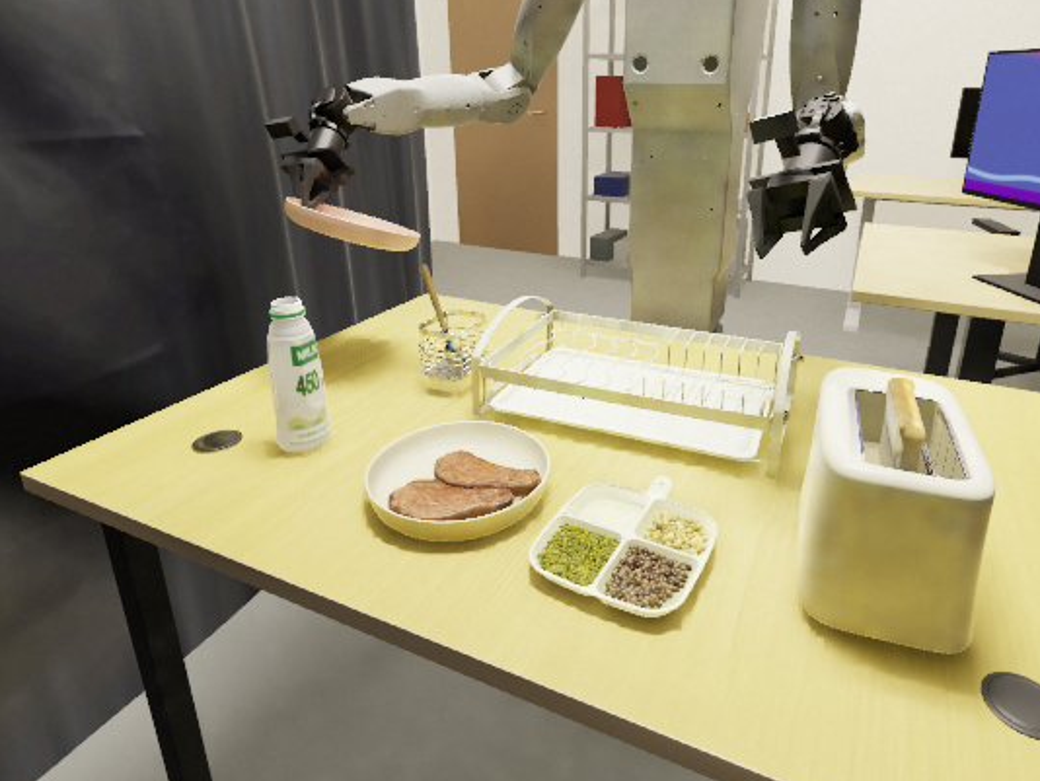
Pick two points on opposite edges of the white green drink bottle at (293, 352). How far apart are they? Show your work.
True size: about 19.9 cm
Opposite edges: (286, 298), (306, 451)
Size in the image = sqrt((306 - 286)^2 + (451 - 298)^2) = 154 px
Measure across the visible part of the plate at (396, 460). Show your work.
True size: about 20.9 cm
Opposite edges: (364, 481), (547, 481)
Size in the image = 547 - 364 = 183 px
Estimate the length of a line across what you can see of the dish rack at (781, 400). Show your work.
True size: about 42.8 cm
Opposite edges: (479, 340), (790, 406)
Size in the image = sqrt((790 - 479)^2 + (406 - 340)^2) = 318 px
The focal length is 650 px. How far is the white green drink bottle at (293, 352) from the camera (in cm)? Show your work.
Depth = focal length * true size / size in the image = 650 * 19.9 / 154 = 84.0 cm
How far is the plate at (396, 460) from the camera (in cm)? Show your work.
Depth = focal length * true size / size in the image = 650 * 20.9 / 183 = 74.2 cm
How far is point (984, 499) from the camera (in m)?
0.501
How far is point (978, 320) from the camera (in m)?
1.524
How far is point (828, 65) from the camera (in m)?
1.128
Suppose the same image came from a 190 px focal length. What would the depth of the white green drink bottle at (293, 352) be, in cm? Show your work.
Depth = focal length * true size / size in the image = 190 * 19.9 / 154 = 24.6 cm
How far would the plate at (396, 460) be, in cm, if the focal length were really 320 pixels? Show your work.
Depth = focal length * true size / size in the image = 320 * 20.9 / 183 = 36.5 cm
